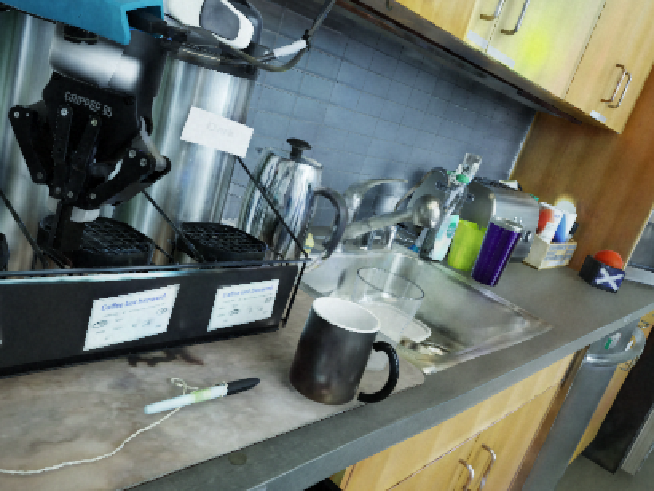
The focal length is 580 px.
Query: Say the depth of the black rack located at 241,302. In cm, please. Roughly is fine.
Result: 70
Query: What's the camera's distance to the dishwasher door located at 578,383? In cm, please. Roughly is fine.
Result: 146
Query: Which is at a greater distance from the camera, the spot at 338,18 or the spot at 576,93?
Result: spot at 576,93
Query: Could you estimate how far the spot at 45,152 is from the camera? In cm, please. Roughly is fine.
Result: 44
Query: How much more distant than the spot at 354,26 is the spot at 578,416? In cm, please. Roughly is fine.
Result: 47
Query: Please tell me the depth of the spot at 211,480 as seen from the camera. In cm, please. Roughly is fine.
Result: 49
